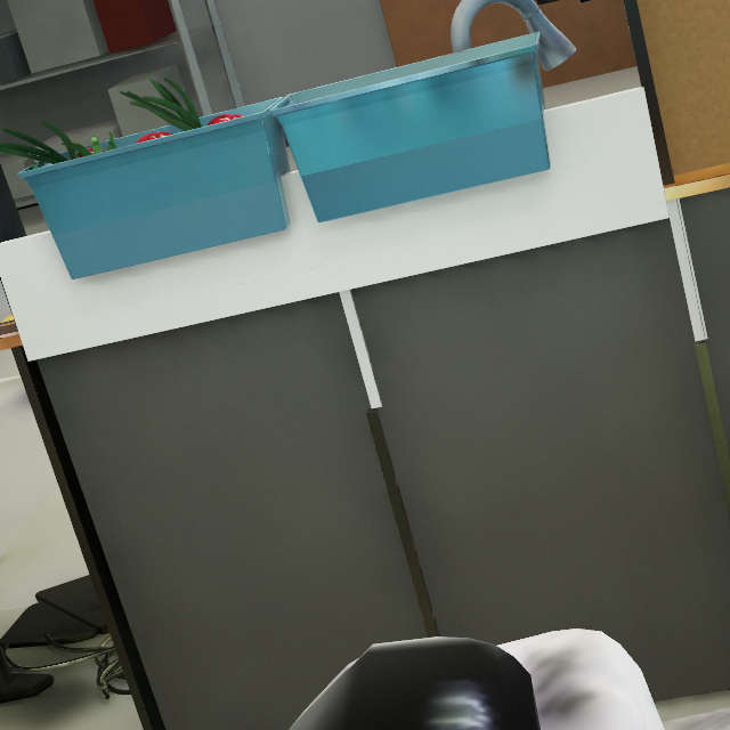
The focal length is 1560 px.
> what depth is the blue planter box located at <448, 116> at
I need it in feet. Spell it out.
five feet
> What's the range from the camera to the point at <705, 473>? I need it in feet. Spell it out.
five feet
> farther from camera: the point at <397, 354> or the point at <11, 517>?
the point at <11, 517>
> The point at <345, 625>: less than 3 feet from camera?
no
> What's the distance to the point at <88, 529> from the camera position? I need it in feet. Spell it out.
six feet
